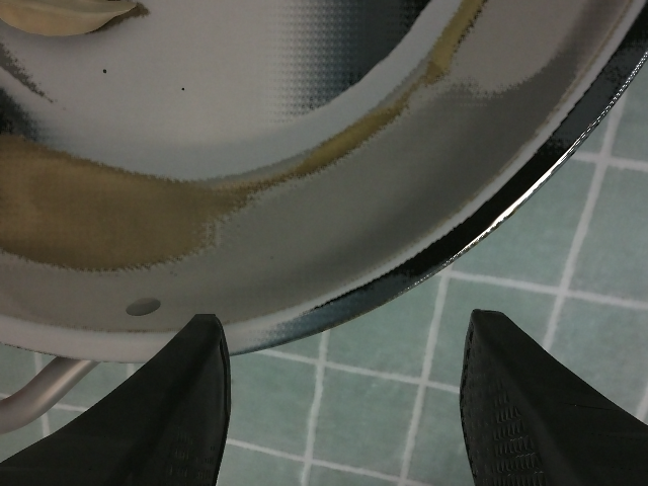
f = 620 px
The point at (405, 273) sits 139 mm from the camera.
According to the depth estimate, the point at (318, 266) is 163 mm from the camera.
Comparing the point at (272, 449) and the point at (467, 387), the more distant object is the point at (272, 449).
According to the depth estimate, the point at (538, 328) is 217 mm from the camera.
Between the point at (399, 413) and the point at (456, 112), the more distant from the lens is the point at (399, 413).
